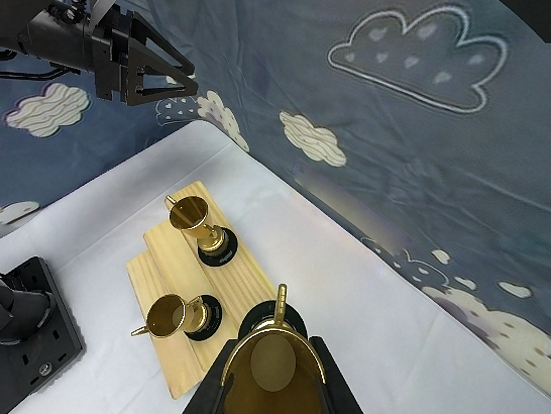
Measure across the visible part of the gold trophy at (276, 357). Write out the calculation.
Real size ≈ 2.8 cm
Endpoints: (229, 357), (318, 357)
Apparent size = 318 - 229 = 89 px
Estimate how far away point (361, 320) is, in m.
0.34
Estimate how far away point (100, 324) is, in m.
0.34
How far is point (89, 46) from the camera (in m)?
0.21
